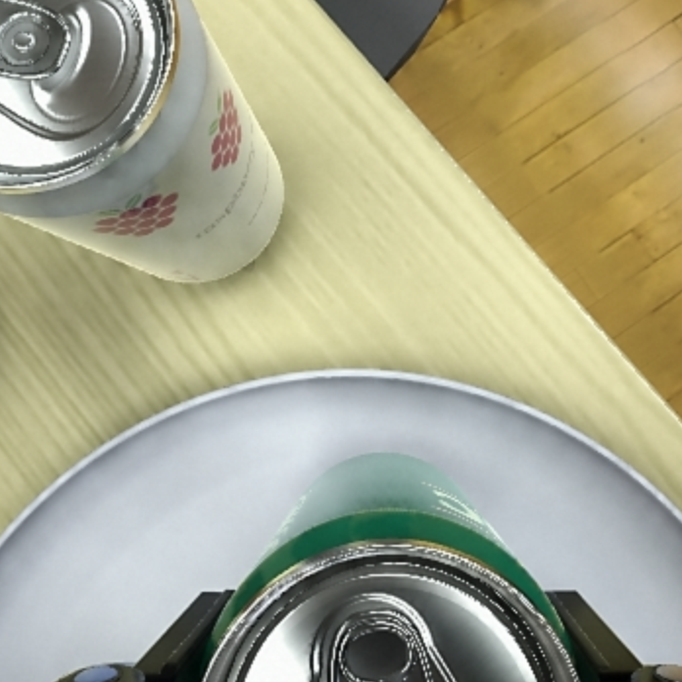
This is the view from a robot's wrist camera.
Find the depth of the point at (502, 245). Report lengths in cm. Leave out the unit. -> 20.6
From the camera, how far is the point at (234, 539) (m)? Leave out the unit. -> 0.204
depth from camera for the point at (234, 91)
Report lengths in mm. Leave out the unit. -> 141
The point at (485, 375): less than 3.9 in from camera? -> no
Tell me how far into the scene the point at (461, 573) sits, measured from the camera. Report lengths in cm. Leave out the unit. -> 9.2
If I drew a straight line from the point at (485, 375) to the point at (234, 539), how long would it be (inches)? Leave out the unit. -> 3.7
